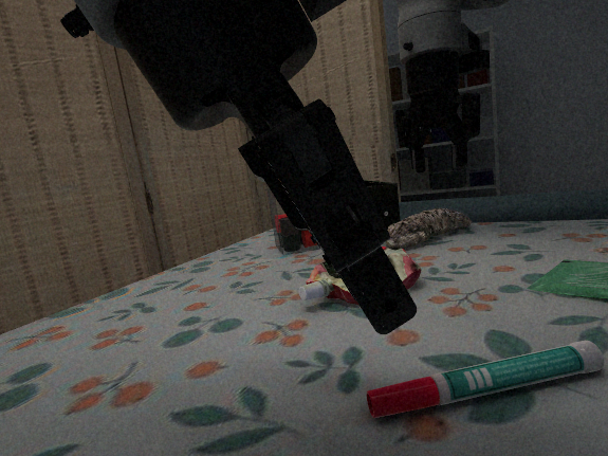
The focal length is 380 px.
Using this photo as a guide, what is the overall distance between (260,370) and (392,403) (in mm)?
108

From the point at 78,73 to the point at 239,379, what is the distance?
79.1cm

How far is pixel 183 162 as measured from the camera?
1.005 m

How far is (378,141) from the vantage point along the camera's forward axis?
1.092m

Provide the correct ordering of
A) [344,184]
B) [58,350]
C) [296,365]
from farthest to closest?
[58,350], [296,365], [344,184]

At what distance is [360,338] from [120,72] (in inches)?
31.72

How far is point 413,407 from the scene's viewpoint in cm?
20.2

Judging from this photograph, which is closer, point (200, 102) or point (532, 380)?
point (200, 102)

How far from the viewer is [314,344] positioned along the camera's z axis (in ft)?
0.990

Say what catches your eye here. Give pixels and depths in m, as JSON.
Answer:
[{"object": "white teal marker", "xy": [583, 352], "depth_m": 0.214}, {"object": "green packet", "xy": [578, 273], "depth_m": 0.348}]

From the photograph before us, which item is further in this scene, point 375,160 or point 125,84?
point 375,160

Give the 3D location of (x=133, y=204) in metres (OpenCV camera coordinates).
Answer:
(-0.383, -0.053, 0.860)

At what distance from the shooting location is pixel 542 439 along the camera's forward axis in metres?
0.175

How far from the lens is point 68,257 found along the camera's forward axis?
0.790 meters

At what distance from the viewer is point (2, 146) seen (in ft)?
2.371

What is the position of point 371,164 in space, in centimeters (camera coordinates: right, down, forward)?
(20.2, -18.8, 111.5)

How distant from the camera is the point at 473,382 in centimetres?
20.5

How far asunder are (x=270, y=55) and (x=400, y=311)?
117 mm
